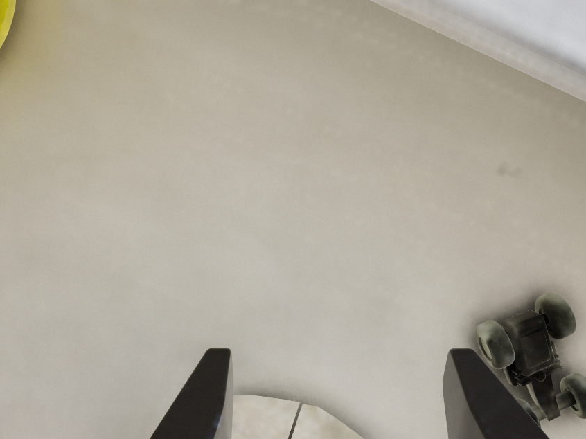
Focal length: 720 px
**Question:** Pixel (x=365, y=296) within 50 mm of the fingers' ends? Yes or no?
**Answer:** no

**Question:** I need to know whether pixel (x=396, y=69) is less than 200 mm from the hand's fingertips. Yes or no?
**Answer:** yes

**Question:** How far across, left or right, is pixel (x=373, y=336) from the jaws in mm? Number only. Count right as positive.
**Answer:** 15

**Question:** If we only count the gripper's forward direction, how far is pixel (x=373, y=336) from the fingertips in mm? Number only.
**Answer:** 56

